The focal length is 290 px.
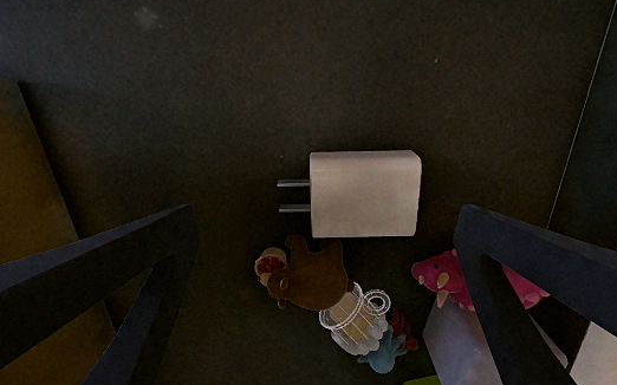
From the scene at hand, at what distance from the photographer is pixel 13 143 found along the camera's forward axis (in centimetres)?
11.8

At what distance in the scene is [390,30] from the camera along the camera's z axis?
108 millimetres

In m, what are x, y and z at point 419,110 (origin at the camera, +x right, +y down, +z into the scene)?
(0.047, -0.035, 0.120)

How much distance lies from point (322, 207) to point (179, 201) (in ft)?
0.227

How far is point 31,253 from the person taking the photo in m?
0.125

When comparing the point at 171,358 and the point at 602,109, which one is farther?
the point at 171,358

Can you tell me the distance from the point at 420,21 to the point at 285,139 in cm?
7.1

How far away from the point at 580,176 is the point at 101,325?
0.777ft

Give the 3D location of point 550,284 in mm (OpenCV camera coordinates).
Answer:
(45, 17, 53)

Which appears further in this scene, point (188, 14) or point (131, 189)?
point (131, 189)

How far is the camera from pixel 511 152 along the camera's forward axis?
125 millimetres

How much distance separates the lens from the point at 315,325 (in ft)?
0.551

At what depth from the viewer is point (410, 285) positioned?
0.509 feet

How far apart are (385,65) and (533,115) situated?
0.067 m

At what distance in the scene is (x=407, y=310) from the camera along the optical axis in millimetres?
162

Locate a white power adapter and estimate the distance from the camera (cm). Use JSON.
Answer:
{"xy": [382, 204], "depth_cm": 11.8}

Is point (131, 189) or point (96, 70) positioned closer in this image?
point (96, 70)

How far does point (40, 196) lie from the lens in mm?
129
